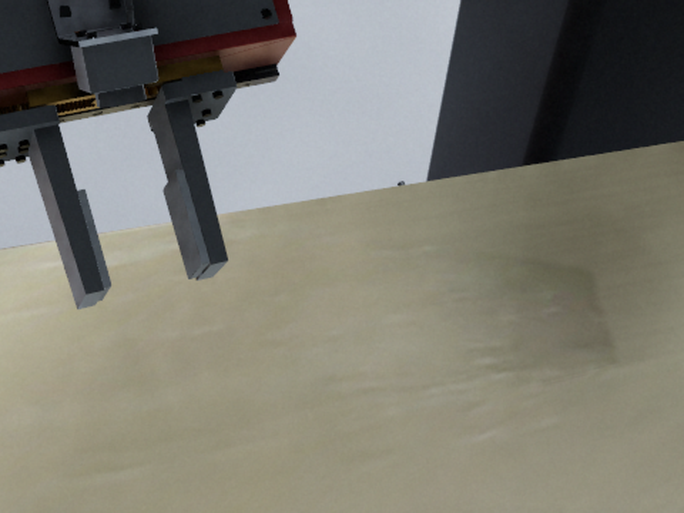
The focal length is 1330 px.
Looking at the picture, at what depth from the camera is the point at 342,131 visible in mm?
1663

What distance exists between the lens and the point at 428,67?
173.0 centimetres

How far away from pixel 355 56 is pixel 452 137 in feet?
2.06

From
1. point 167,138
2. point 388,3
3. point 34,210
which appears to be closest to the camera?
point 167,138

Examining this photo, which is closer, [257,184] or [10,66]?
[10,66]

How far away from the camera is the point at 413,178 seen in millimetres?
1628

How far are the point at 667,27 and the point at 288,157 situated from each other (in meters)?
0.80

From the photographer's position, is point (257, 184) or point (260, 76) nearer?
point (260, 76)

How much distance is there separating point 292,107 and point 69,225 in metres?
1.23

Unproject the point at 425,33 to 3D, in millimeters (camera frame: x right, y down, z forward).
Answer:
(111, -296, 1764)

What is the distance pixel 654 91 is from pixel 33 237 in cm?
83.9

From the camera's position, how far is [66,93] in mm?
471

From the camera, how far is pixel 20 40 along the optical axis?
46.6 cm

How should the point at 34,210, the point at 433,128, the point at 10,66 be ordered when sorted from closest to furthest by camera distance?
the point at 10,66, the point at 34,210, the point at 433,128

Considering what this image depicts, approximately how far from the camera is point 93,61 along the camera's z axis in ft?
1.45

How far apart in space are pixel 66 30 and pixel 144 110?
1.21 m

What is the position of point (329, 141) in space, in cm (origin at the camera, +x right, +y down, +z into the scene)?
(-1.5, -14.3, 165.3)

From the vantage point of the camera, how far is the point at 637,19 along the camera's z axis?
0.87 metres

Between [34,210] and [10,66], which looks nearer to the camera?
[10,66]

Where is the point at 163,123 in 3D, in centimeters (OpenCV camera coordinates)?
(-6.6, -4.9, 49.3)

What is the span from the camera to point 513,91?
98.2 cm

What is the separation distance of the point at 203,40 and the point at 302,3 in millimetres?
1320

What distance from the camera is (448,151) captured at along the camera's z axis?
1152 mm
